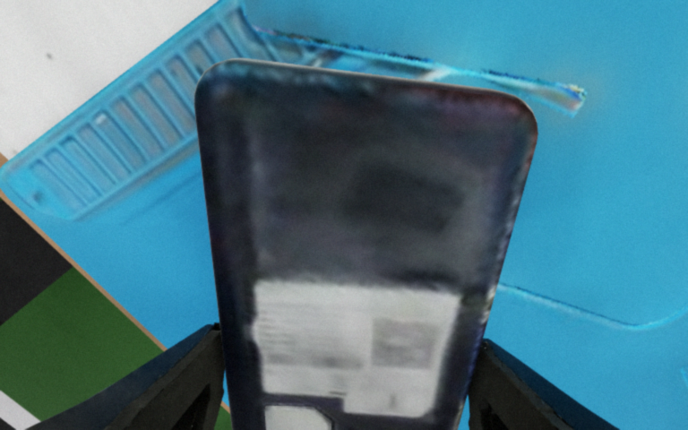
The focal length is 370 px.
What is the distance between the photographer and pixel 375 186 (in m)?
0.069

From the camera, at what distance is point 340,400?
0.309 feet

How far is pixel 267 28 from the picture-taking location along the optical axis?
0.317 feet

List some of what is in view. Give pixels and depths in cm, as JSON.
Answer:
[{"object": "opened black phone", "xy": [402, 184], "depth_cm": 6.8}]

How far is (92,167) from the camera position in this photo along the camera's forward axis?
115 mm

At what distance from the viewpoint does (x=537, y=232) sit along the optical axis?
0.395 ft

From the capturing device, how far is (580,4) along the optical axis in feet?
0.304

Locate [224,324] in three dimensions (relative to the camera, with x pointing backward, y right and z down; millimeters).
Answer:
(-85, -27, 25)

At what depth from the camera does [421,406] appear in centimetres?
9.4

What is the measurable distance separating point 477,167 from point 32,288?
0.264 meters

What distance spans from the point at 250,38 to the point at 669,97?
0.115m

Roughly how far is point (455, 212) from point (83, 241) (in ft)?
0.405

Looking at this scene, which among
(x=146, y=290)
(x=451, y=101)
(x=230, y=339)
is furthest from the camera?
(x=146, y=290)

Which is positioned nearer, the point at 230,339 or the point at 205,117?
the point at 205,117

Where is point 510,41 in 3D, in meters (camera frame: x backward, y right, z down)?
(-0.097, 0.043, -0.045)

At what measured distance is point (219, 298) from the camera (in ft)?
0.268

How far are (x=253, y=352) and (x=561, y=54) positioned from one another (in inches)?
4.28

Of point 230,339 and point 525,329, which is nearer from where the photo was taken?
point 230,339
